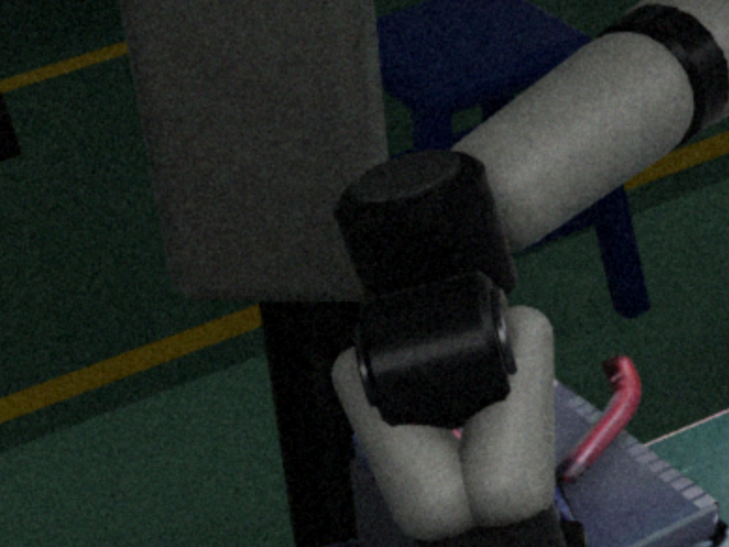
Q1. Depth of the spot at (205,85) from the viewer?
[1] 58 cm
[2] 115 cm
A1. 2

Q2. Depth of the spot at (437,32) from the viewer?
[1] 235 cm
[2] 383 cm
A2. 1

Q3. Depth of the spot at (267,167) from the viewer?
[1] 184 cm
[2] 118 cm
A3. 2

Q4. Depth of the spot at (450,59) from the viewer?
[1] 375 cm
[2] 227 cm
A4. 2

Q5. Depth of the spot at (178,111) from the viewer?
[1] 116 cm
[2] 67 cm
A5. 1

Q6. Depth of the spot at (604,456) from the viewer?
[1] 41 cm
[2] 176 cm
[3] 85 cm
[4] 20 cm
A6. 3

